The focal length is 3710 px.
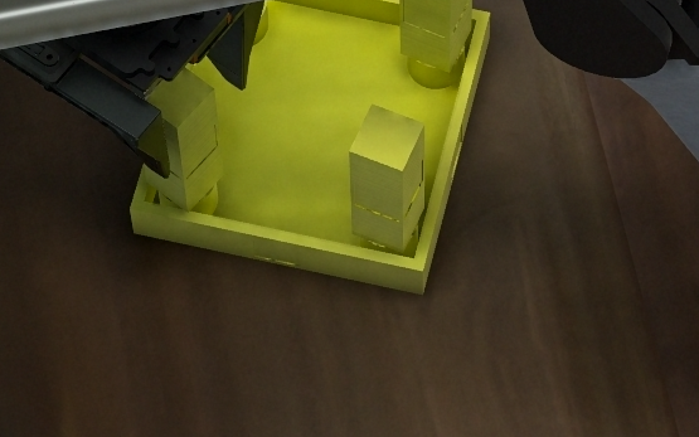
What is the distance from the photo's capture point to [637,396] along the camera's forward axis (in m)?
1.981

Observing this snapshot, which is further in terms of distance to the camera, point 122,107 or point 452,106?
point 452,106

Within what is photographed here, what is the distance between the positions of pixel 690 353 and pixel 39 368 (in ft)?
1.148

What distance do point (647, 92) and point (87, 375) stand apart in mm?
401

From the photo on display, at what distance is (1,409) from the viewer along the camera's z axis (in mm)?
1984

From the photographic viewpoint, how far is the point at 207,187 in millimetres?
1999

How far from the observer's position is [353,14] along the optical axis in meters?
2.078

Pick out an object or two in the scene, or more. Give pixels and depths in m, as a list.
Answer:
- yellow table leg [399,199]: 1.929 m

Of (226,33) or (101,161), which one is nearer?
(226,33)

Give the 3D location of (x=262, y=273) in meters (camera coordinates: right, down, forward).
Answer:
(-0.047, 0.030, 2.017)

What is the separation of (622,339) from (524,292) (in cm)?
5.9

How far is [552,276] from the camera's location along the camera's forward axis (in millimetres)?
2013

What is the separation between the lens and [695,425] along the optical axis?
197.3cm

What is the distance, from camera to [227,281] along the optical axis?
79.33 inches

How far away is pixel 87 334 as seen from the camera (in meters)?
2.003

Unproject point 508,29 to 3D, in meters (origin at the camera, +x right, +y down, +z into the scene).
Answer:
(0.089, -0.106, 2.080)

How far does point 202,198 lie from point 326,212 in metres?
0.071
